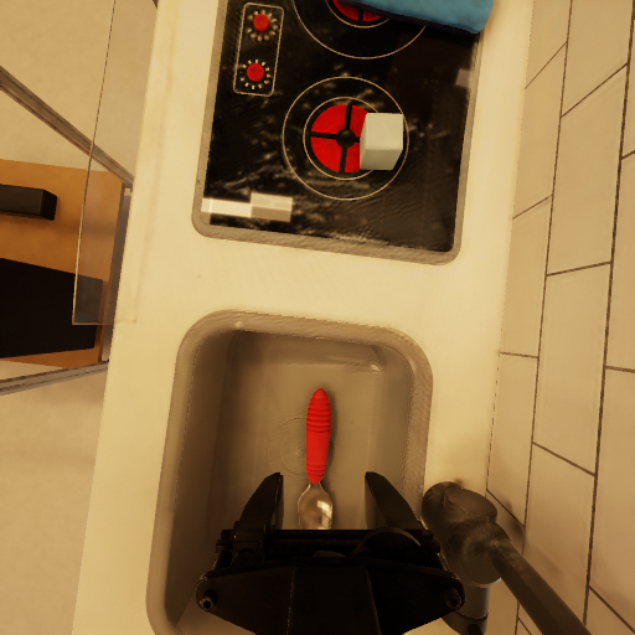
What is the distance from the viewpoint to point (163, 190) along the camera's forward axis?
202 millimetres

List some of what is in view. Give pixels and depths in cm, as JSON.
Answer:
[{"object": "cube", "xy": [380, 146], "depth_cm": 17.6}, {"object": "spoon", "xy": [319, 430], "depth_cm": 24.7}]

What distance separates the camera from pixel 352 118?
7.92 inches

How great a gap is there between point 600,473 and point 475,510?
2.64 inches

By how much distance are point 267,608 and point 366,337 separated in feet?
0.470

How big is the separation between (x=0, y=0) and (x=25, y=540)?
4.643 ft

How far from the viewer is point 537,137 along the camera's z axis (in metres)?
0.190

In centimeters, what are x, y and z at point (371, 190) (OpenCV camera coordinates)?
(3.9, -9.2, 20.0)

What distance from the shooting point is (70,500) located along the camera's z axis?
2.326ft

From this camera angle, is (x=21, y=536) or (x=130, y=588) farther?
(x=21, y=536)

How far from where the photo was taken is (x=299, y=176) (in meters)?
0.199

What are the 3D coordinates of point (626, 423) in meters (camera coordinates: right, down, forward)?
(0.132, 0.045, 0.118)

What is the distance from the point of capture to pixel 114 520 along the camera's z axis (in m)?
0.195

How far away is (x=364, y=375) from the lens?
10.47 inches

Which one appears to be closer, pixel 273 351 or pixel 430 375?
pixel 430 375

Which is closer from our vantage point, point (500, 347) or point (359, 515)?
point (500, 347)

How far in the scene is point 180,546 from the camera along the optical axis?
0.206 metres

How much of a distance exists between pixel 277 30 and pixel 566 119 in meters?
0.204
